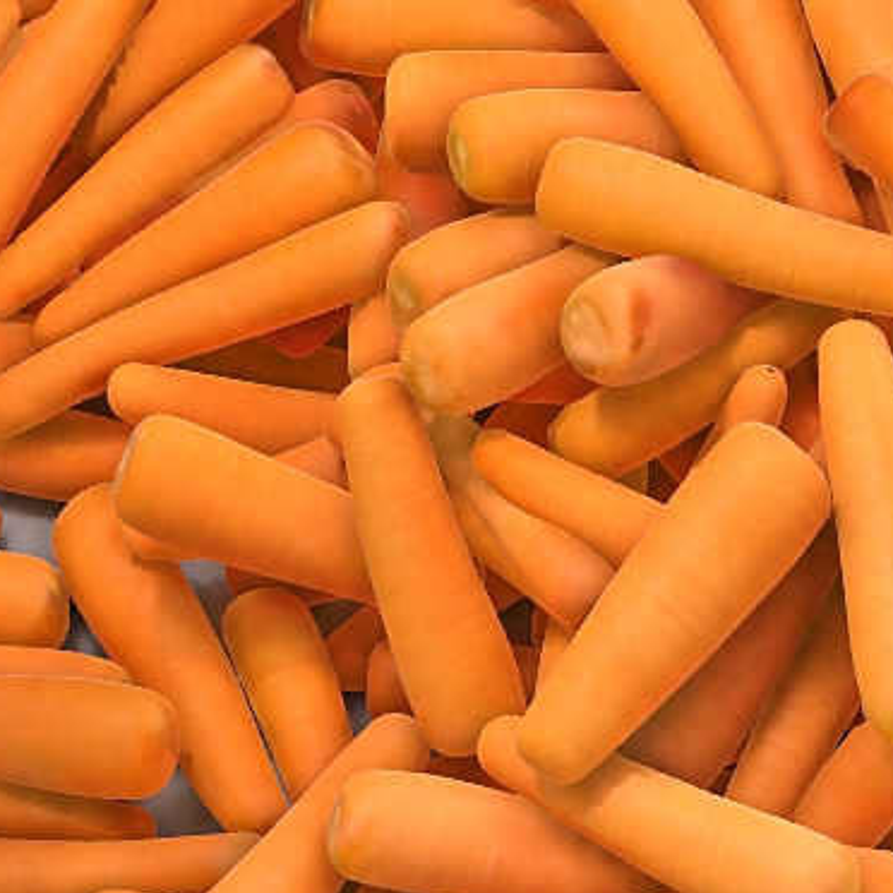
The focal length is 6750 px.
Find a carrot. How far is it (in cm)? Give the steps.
Pixel: (685, 217)
Opposite edges: (759, 290), (784, 204)
Size in pixels = √((784 - 759)² + (290 - 204)²) = 90 px
Physical size ≈ 3.5 cm
Depth = focal length × physical size / size in pixels = 6750 × 3.5 / 90 = 262.5 cm
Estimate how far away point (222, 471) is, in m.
2.670
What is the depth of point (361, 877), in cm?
262.0
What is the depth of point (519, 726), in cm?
260.9
